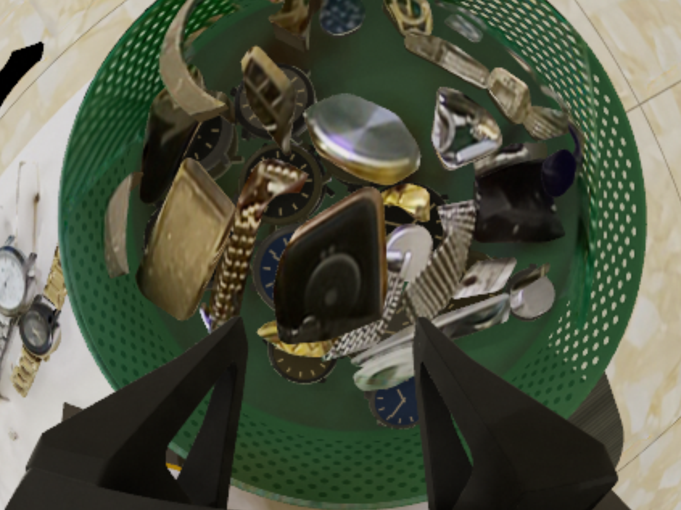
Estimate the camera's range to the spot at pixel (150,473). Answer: 2.3 inches.
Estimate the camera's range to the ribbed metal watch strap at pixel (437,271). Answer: 6.4 inches.
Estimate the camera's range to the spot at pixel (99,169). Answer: 5.7 inches.
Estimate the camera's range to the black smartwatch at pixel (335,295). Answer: 5.7 inches.
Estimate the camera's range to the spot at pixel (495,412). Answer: 2.5 inches.
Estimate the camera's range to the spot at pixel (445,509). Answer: 3.4 inches.
